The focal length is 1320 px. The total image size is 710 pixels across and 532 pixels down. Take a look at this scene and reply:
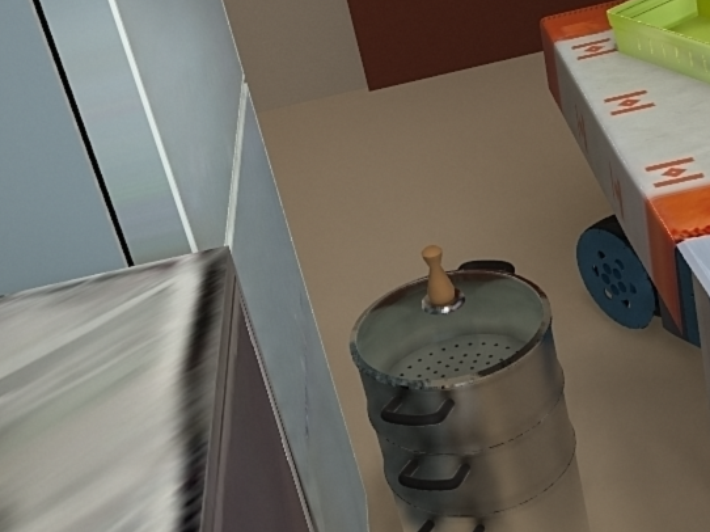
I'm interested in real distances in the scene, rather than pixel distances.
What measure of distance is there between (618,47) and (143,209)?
583 mm

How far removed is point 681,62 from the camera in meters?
1.32

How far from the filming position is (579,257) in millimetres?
2266

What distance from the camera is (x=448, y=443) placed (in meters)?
1.63

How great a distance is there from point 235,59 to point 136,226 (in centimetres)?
53.9

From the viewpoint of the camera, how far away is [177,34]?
123.9cm

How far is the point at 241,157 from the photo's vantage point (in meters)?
1.47

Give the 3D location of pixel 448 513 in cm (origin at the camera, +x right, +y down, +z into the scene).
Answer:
(11.8, 31.2, 168.7)

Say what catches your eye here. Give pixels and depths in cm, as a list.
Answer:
- steamer tier (541, 456): 167.1 cm

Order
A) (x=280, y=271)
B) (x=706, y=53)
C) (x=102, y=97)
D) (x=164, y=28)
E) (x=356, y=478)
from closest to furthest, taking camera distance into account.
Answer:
1. (x=102, y=97)
2. (x=164, y=28)
3. (x=706, y=53)
4. (x=280, y=271)
5. (x=356, y=478)

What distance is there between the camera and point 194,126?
1226 mm

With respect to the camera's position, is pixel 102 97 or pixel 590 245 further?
pixel 590 245

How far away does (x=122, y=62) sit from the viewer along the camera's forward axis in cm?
102.4

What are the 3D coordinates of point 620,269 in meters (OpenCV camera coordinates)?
(0.433, 0.005, 2.176)

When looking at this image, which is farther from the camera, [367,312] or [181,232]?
[367,312]

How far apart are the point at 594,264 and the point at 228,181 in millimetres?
1037

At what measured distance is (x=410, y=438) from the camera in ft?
5.41

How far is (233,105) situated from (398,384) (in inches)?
15.40
